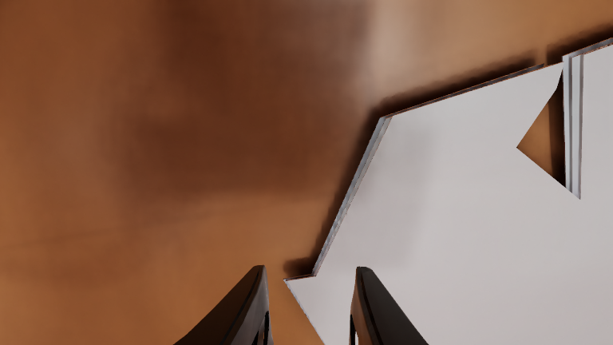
Question: Where is the white box blank at pixel [372, 138] left-right relative to the gripper fingers, and how far?
Answer: 21 mm to the right

Question: Is the spot at pixel [81, 172] at a distance of less than 50 mm from the tips of the gripper fingers? (yes/no)
Answer: no

Question: how much do we translate the arm in the plane normal to the approach direction to target the spot at pixel [378, 108]
Answer: 24 mm to the right, then 36 mm up

Question: For the tool to point directly at the white box blank at pixel [372, 138], does it move up or down in the camera picture?
Answer: up

Question: At what distance from the camera does the white box blank at pixel [372, 138] appear?
Answer: 120 mm

